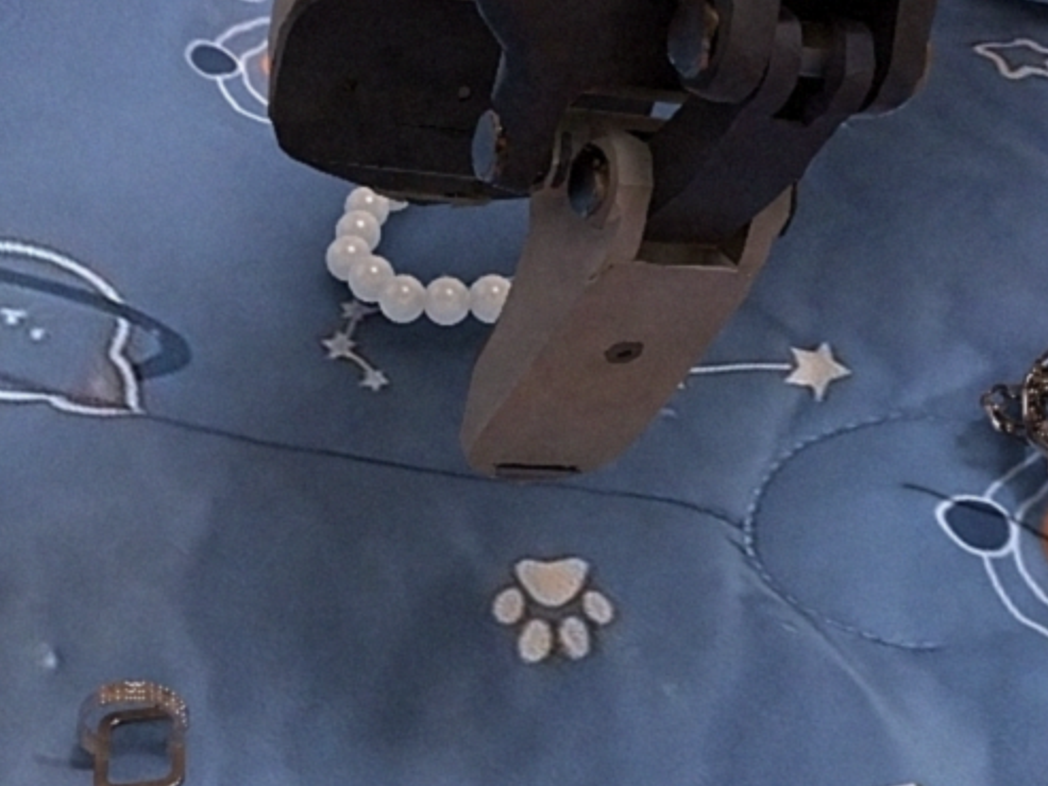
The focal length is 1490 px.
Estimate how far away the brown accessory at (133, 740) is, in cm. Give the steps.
Real size ~ 1.7 cm
Edge pixels: (79, 740), (186, 740)
Apparent size = 186 - 79 = 107 px
Distance from the camera = focal length * real size / apparent size = 1490 * 1.7 / 107 = 23.7 cm
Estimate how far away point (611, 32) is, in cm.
15.0
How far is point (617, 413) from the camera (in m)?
0.180
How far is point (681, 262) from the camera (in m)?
0.155
